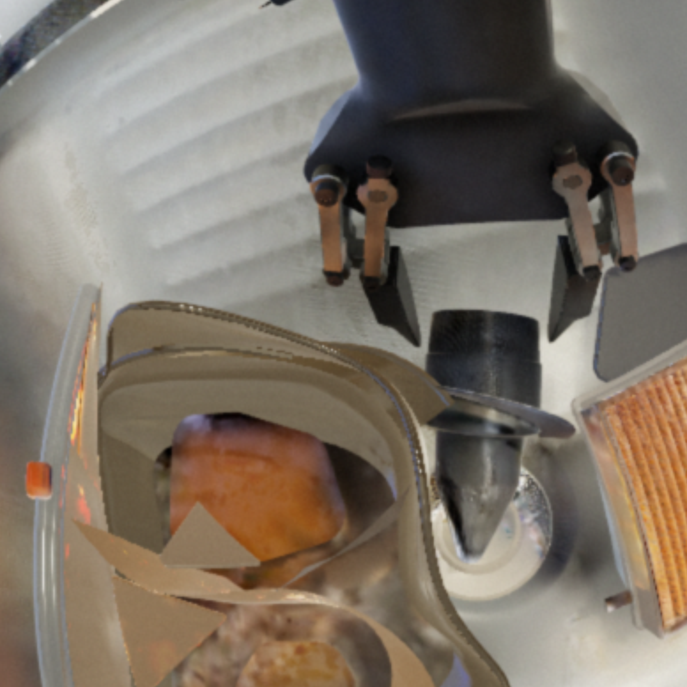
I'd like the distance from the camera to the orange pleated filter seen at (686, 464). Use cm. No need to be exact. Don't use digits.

thirteen centimetres

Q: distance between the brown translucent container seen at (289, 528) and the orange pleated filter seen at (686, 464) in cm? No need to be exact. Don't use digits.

seventeen centimetres

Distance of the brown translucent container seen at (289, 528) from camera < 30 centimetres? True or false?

true

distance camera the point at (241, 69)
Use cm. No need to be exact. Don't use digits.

seventeen centimetres

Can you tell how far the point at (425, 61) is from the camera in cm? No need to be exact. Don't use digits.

seven centimetres

